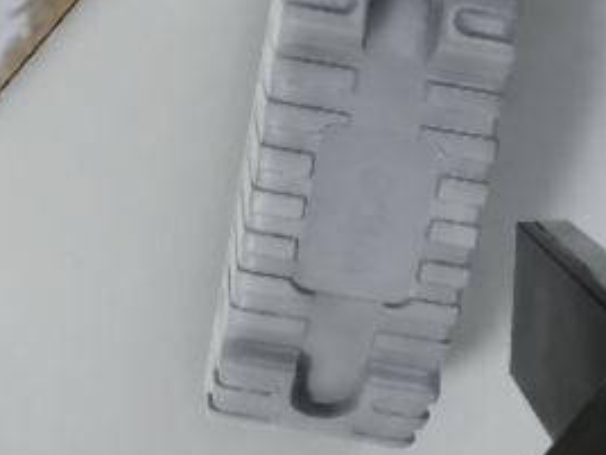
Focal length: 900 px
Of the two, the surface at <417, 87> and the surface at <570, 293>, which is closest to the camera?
surface at <570, 293>

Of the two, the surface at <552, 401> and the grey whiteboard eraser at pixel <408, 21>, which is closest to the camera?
surface at <552, 401>

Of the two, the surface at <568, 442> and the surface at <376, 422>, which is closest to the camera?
surface at <568, 442>

